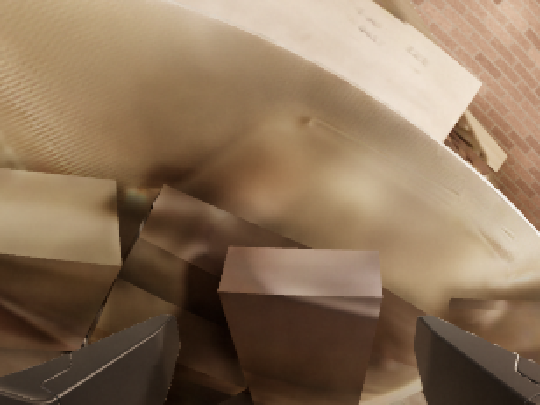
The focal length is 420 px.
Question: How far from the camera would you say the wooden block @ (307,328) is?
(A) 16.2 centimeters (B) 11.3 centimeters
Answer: (B)

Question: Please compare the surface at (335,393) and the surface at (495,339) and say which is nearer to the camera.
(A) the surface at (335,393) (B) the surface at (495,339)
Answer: (A)

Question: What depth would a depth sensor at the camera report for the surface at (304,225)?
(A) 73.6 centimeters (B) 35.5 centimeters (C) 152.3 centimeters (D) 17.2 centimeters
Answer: (D)

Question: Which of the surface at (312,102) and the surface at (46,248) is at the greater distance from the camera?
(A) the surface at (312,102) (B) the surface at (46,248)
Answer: (A)

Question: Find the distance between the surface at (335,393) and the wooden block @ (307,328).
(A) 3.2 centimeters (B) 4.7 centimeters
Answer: (B)

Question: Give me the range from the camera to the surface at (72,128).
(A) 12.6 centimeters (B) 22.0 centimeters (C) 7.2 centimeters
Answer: (A)

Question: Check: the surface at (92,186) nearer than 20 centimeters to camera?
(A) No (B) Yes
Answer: (B)

